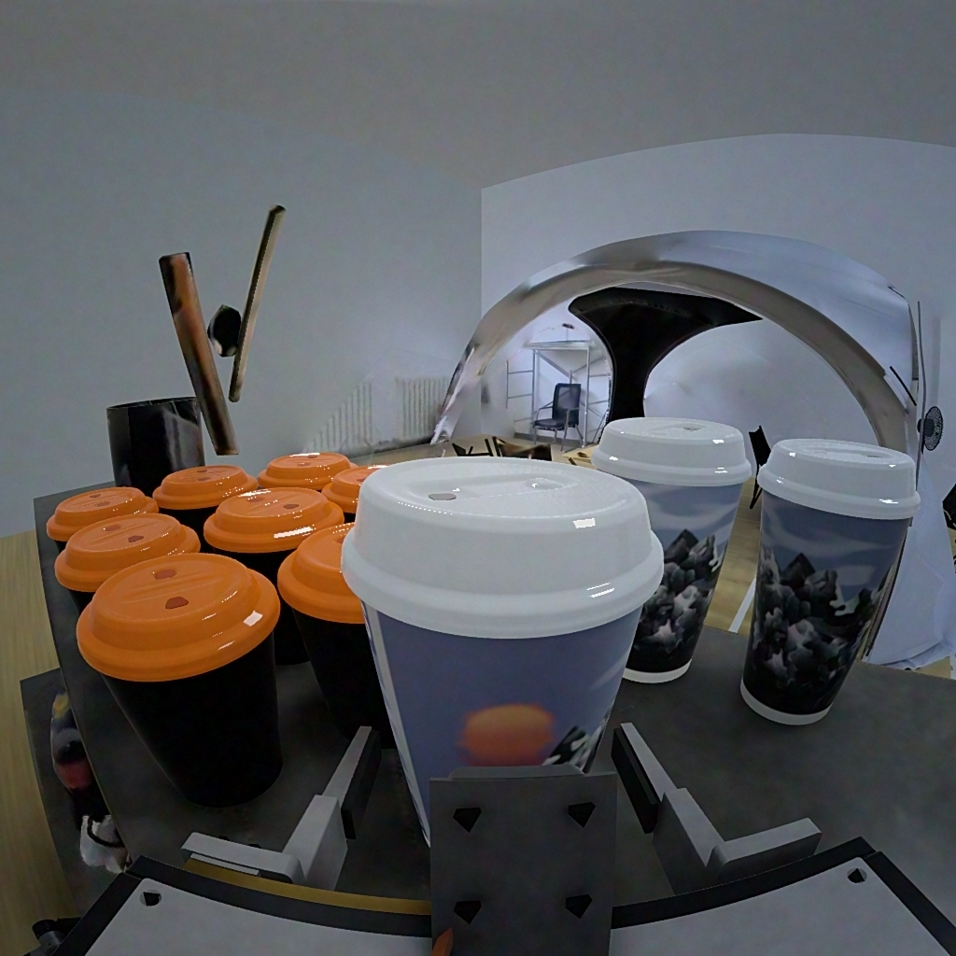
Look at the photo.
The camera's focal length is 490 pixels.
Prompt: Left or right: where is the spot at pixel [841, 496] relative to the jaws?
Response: right

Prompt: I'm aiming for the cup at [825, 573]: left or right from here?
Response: right

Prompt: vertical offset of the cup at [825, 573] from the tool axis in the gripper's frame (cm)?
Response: up by 4.9

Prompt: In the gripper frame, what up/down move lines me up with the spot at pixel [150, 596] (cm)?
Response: up by 4.8

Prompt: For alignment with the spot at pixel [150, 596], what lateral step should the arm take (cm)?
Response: left by 13.3

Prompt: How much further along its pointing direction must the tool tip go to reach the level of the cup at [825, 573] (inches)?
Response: 1.2

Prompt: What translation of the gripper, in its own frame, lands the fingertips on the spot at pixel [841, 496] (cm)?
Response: right by 14.9, up by 8.5, forward by 2.0

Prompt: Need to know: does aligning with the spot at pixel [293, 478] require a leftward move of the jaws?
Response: yes

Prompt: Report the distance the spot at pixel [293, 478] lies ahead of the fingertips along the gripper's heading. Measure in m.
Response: 0.217

